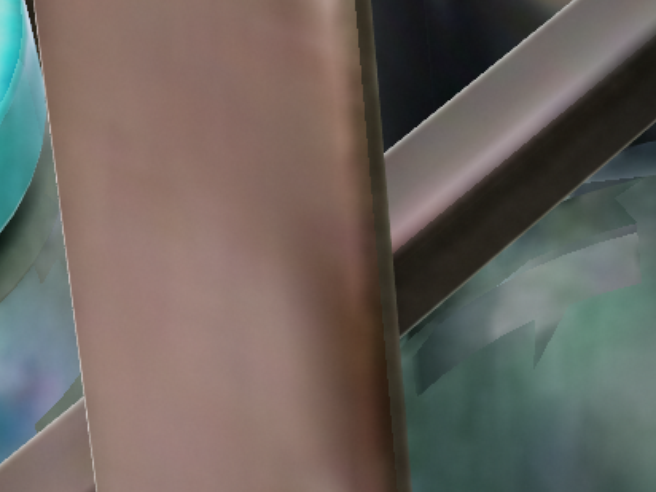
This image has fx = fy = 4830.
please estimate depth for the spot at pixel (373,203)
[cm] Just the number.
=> 23.2
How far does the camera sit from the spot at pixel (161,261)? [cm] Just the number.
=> 24.3
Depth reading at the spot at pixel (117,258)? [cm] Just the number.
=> 24.4
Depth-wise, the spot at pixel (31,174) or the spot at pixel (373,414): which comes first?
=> spot at pixel (373,414)
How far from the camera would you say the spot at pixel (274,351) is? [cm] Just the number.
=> 24.1
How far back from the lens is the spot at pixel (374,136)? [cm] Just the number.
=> 23.1
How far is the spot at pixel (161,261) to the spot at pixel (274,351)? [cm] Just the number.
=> 0.7
